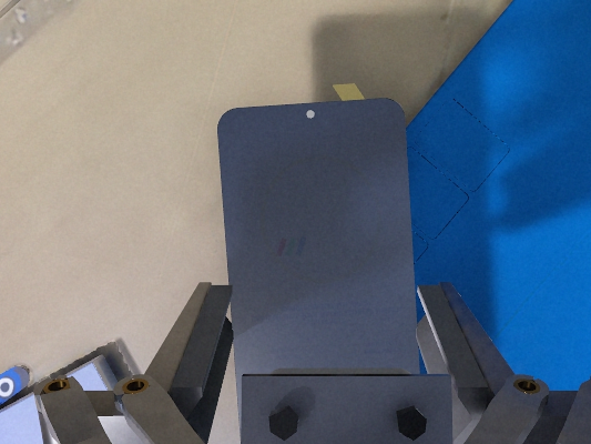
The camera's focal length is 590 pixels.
1. camera to pixel (63, 232) distance pls
Answer in mm. Don't use digits.
Two hundred sixty-eight millimetres.
2. camera to pixel (282, 82) distance pls
Answer in mm. Don't use digits.
Two hundred sixty-four millimetres.
3. camera to pixel (498, 159) distance pls
Answer in mm. Don't use digits.
Two hundred sixty-two millimetres.
4. camera to pixel (529, 363) distance pls
Answer in mm. Don't use digits.
Two hundred sixty-six millimetres.
